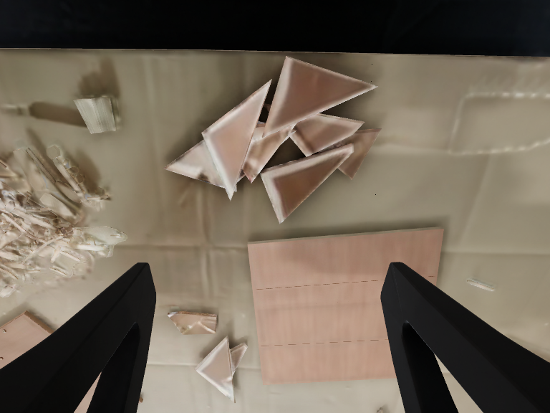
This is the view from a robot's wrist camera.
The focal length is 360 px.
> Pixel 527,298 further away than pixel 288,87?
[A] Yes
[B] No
[A] Yes
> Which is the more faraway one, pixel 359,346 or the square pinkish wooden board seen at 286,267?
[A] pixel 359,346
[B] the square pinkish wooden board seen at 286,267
[A] pixel 359,346
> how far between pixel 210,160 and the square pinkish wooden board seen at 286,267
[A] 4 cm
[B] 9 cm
[B] 9 cm
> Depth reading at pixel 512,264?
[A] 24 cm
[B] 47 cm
[A] 24 cm
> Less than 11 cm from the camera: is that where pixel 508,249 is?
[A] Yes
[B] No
[B] No
